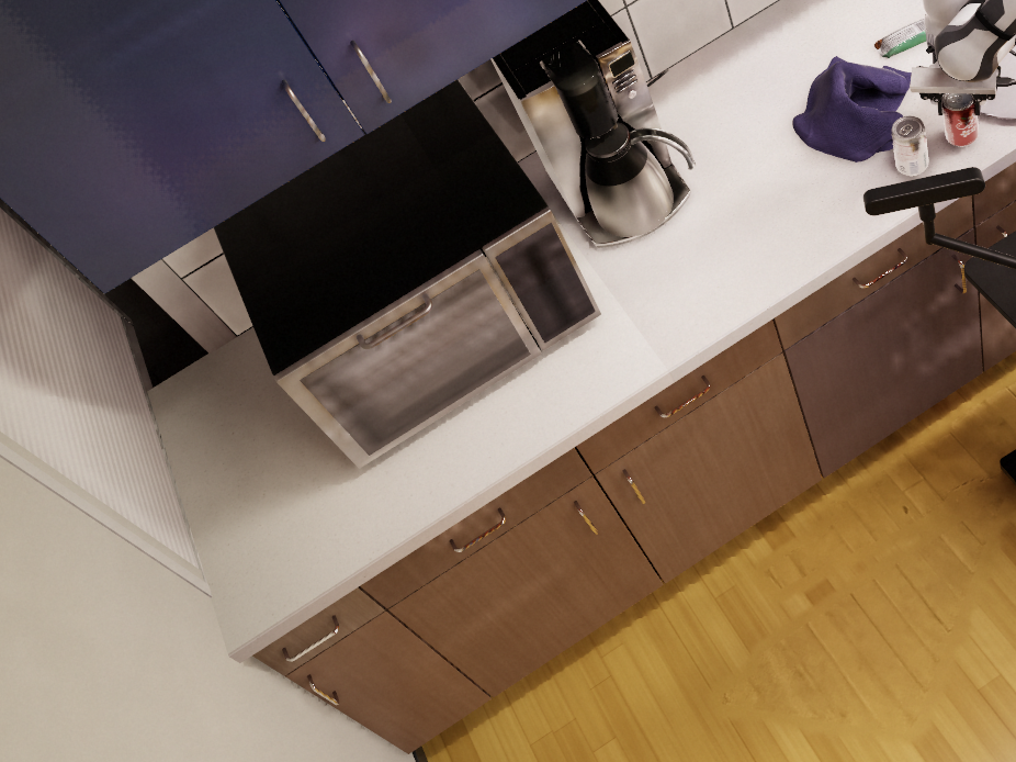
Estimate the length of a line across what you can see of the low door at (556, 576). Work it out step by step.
Physical size ~ 44.0 cm
Edge pixels: (440, 653), (628, 530)
Apparent size = sqrt((628 - 440)**2 + (653 - 530)**2) = 225 px
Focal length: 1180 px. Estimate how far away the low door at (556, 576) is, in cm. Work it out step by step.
Depth = focal length * physical size / apparent size = 1180 * 44.0 / 225 = 230.8 cm
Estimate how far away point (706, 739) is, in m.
2.481
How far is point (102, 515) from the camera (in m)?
1.793
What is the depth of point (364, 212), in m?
1.976
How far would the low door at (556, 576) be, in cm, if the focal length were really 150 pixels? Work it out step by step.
Depth = focal length * physical size / apparent size = 150 * 44.0 / 225 = 29.3 cm
